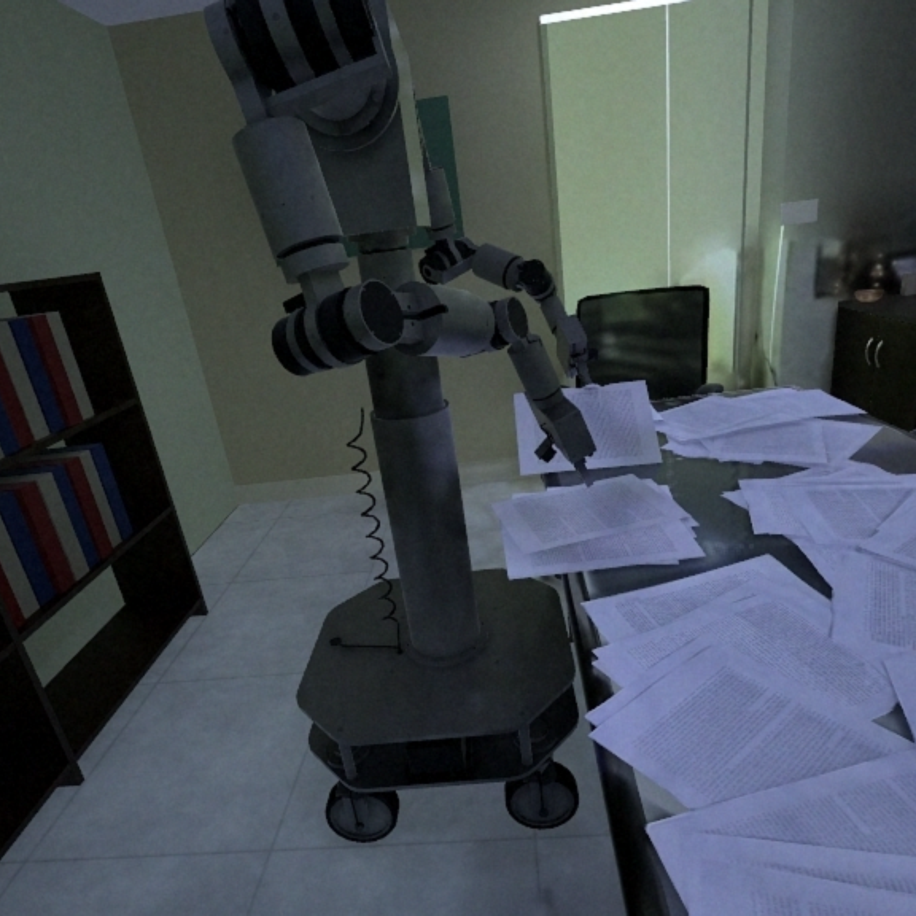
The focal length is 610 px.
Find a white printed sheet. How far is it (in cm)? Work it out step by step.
Pixel: (584, 519)
Edge pixels: (505, 529), (659, 494)
Apparent size = sqrt((659 - 505)**2 + (529 - 494)**2) = 158 px
Actual size ~ 29.5 cm
Depth = focal length * actual size / apparent size = 610 * 29.5 / 158 = 113.9 cm
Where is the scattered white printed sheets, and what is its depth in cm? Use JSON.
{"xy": [794, 826], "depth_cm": 50.8}
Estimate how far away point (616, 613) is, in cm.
81.9
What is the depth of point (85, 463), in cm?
180.5
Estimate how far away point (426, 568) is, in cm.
124.7
